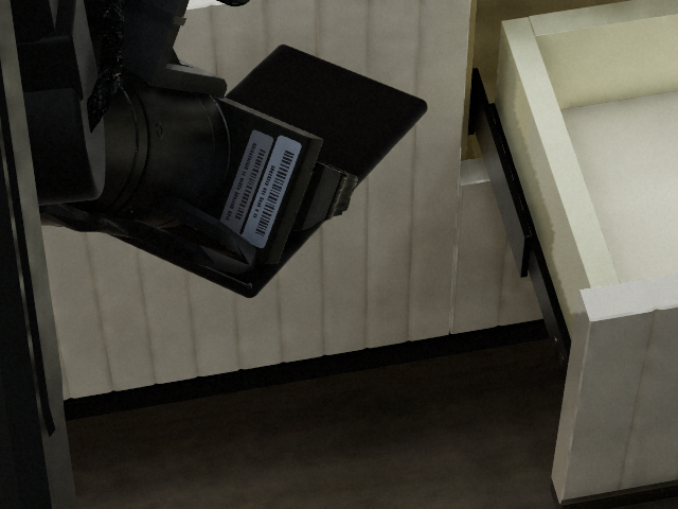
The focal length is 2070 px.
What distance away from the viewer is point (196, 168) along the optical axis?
0.73m

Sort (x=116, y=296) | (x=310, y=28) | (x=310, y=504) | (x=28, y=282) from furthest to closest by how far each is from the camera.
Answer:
(x=310, y=504) → (x=116, y=296) → (x=310, y=28) → (x=28, y=282)

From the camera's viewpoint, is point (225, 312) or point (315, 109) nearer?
point (315, 109)

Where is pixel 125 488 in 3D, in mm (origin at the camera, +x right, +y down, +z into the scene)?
(-133, 145, 1287)

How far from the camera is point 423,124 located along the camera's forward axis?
3.414 ft

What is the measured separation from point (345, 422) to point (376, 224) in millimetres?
248

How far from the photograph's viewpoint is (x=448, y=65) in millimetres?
1008

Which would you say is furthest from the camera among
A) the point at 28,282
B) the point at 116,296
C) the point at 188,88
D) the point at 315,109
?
the point at 116,296

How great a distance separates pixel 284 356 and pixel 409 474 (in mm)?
154

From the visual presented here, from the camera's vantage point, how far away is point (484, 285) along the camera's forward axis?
45.88 inches

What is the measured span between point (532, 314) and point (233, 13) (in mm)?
330

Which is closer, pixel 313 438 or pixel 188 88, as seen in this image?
pixel 188 88

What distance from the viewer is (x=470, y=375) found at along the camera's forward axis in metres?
1.33

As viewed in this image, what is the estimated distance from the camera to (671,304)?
2.777 ft

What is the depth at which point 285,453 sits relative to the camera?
1.30 m

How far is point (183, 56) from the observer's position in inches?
38.02

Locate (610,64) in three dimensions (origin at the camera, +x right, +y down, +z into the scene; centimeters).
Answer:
(13.6, -9.5, 103.5)

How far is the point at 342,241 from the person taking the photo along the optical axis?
43.52 inches

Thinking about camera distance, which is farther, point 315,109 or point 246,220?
point 315,109

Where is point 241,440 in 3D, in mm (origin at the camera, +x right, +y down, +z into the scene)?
(-62, 117, 1307)

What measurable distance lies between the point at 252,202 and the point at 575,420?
221 millimetres

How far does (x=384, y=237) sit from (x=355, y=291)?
48mm

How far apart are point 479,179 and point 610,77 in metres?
0.09
